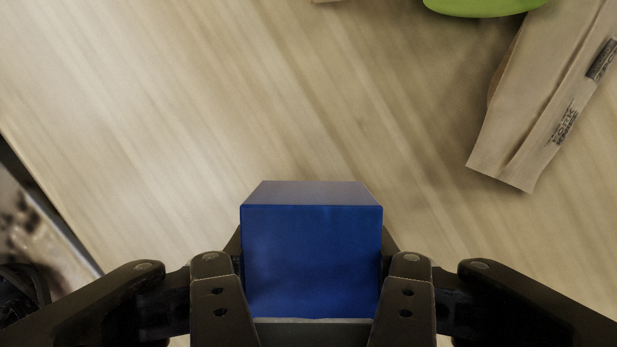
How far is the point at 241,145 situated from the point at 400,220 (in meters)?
0.102

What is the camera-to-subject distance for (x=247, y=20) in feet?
0.591

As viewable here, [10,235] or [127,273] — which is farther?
[10,235]

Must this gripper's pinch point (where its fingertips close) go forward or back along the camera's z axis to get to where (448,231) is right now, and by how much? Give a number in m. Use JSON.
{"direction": "forward", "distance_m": 0.042}

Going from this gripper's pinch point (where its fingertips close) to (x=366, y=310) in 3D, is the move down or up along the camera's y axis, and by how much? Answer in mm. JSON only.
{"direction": "down", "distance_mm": 18}

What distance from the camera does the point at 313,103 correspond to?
0.612 feet

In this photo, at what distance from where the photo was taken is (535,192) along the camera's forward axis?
0.625 feet

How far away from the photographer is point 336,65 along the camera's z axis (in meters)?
0.183

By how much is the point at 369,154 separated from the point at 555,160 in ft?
0.338

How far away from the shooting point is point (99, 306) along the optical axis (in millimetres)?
80

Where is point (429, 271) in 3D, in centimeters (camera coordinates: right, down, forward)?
(3.5, 2.8, 9.6)

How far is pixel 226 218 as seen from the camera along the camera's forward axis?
200 millimetres

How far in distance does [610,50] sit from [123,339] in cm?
23.1

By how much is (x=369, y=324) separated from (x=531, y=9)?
16.1cm

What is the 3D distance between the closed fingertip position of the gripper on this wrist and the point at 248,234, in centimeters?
4.3

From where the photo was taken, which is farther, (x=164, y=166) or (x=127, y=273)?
(x=164, y=166)

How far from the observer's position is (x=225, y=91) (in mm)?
187

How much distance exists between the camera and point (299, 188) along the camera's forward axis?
147 mm

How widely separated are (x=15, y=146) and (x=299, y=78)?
17.1 cm

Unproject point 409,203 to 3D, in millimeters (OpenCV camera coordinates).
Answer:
(58, 18, 194)

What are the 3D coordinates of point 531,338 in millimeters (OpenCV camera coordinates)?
(52, 39, 79)

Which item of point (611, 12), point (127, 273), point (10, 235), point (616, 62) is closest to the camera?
point (127, 273)

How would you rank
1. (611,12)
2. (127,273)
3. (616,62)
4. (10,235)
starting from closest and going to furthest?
(127,273) < (611,12) < (616,62) < (10,235)

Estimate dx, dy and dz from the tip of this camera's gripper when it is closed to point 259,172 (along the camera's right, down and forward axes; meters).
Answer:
(-0.029, -0.033, 0.040)

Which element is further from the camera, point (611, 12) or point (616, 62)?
point (616, 62)

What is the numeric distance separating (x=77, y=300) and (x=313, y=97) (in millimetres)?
140

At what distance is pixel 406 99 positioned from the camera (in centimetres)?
18.4
